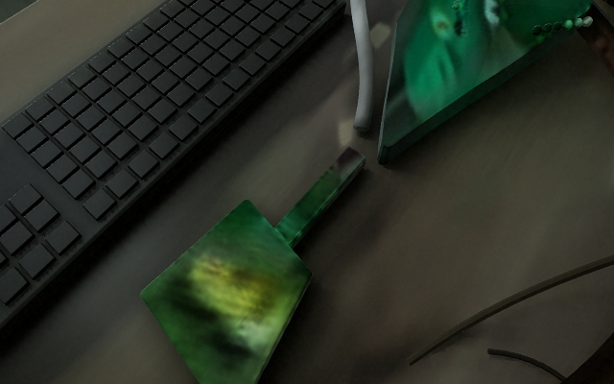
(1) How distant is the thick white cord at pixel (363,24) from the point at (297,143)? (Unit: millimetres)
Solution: Roughly 106 millimetres
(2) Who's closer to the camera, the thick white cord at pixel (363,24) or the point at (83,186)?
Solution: The point at (83,186)
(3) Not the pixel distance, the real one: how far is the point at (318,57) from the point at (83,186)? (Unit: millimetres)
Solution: Roughly 205 millimetres
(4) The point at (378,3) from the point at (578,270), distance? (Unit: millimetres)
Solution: Roughly 275 millimetres
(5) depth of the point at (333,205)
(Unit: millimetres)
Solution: Roughly 311 millimetres
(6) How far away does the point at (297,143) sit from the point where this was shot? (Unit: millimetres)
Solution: Roughly 335 millimetres
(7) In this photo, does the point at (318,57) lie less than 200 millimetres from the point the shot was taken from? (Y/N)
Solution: N
